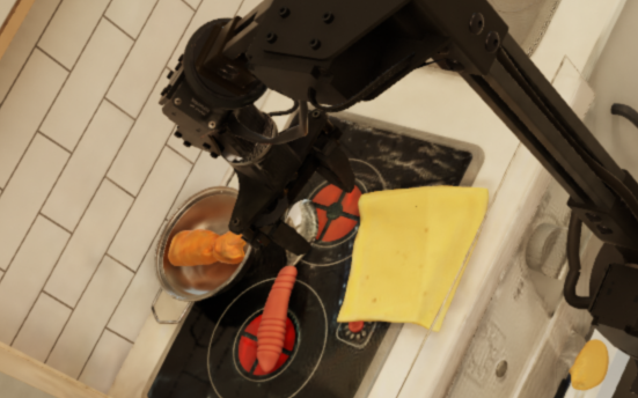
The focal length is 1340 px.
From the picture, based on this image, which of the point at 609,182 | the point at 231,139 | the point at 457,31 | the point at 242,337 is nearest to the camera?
the point at 457,31

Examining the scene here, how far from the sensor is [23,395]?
213.3 centimetres

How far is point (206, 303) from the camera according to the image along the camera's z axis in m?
1.057

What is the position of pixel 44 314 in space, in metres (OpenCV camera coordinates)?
(-0.207, 0.087, 1.013)

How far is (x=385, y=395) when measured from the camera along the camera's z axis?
3.059ft

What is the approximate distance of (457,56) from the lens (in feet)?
1.773

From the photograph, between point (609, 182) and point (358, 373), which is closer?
point (609, 182)

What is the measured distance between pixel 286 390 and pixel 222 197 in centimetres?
17.7

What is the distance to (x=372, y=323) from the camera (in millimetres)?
961

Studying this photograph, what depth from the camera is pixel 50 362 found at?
3.372 feet

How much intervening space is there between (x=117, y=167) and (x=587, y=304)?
0.437 meters

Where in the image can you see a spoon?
[275, 321]

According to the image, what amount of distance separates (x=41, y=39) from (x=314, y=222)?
246 millimetres

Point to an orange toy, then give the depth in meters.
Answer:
(202, 243), 1.051 meters

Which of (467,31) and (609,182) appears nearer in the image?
(467,31)

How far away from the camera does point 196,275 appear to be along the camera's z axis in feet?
3.514

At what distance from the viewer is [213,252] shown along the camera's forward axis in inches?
41.09

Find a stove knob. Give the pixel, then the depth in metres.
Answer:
[552, 245], 0.973 metres

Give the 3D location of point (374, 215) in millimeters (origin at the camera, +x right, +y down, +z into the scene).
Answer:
(41, 12, 995)

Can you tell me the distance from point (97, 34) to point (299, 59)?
49.4 centimetres
